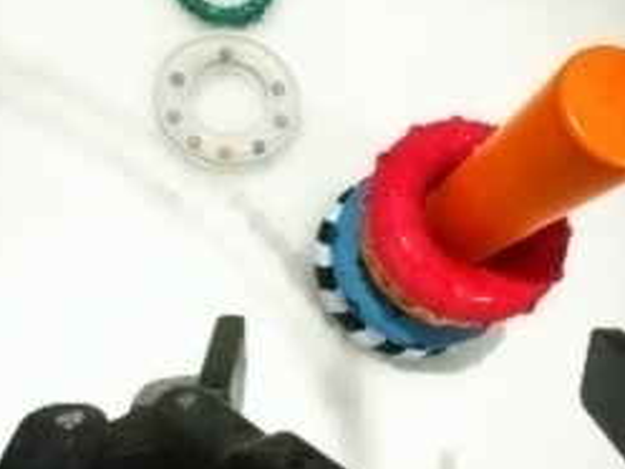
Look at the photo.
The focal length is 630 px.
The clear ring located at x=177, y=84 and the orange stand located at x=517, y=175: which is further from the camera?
clear ring
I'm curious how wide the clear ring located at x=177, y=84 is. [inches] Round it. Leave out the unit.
3
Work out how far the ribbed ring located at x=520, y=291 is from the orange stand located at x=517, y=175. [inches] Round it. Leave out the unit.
3
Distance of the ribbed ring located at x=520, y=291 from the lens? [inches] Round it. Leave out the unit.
10
